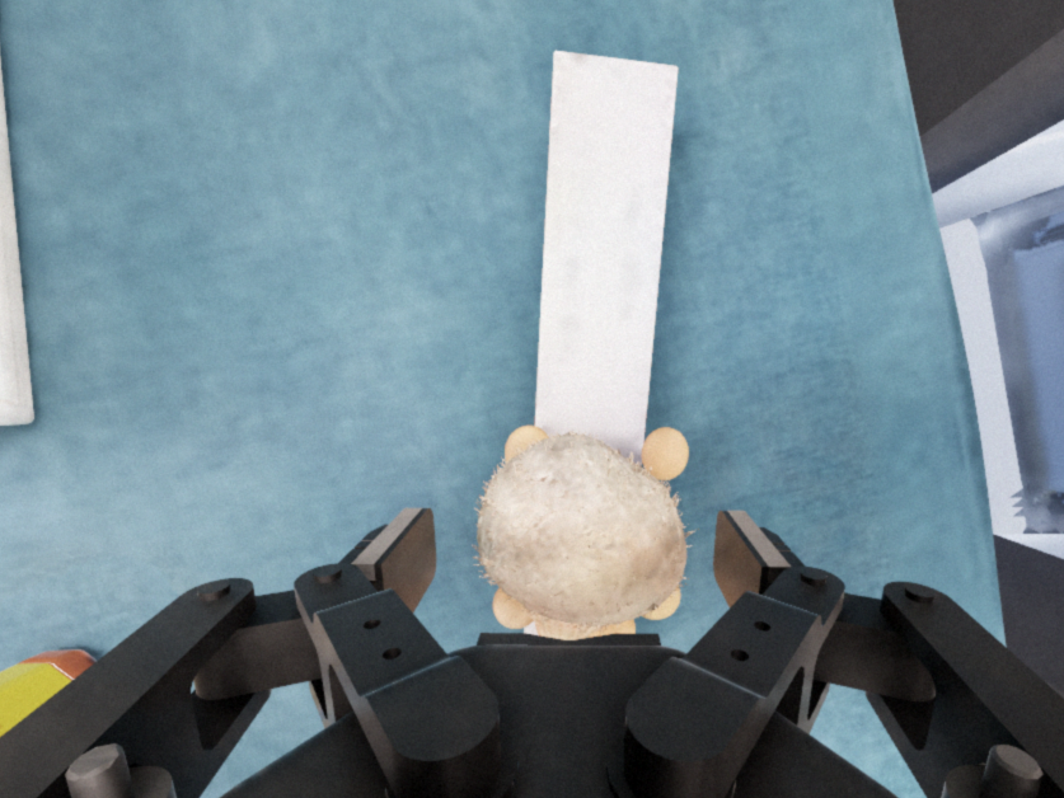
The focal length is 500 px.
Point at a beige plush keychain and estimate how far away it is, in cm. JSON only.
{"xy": [549, 522], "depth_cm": 14.2}
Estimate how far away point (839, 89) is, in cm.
21.1
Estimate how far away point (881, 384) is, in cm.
22.6
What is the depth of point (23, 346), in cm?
21.7
